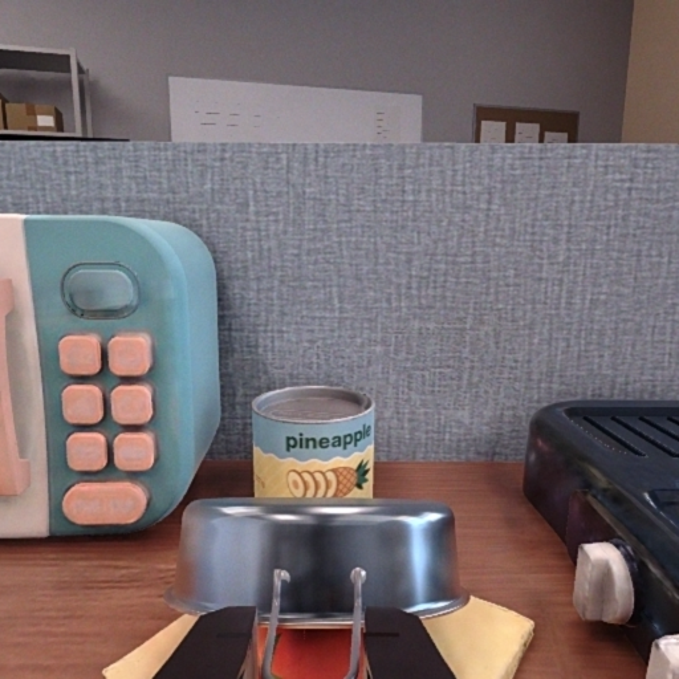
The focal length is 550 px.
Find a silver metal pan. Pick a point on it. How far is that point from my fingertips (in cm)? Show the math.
Where the fingertips would meet: pixel (311, 644), depth ≈ 11.5 cm
Silver metal pan: pixel (251, 555), depth ≈ 14.6 cm
Forward = object depth - fingertip depth = 14.6 - 11.5 = 3.1 cm
Right of the fingertips ≈ -1.7 cm
Down from the fingertips ≈ -0.7 cm
Straight-line distance = √(forward² + right² + down²) = √(3.1² + (-1.7)² + (-0.7)²) = 3.6 cm
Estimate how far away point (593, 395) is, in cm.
36.3
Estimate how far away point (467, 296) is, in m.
0.35
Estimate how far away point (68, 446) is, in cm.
25.0
